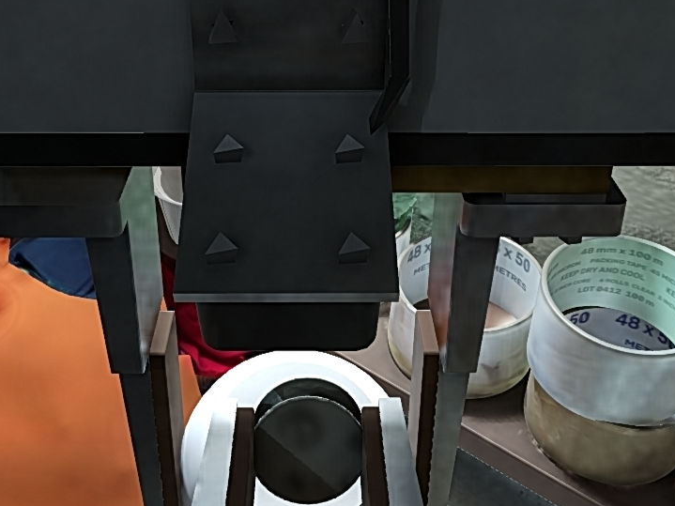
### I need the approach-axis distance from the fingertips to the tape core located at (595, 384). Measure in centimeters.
~20.0 centimeters

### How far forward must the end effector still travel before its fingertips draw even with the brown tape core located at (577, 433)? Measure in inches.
~8.2 inches

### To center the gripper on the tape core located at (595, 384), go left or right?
right

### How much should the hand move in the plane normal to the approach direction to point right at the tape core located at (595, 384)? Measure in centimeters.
12.8 centimeters right, 14.7 centimeters down

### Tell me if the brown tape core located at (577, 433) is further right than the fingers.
yes

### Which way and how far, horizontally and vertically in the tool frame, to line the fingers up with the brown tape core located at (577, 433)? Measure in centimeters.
12.7 centimeters right, 18.3 centimeters down

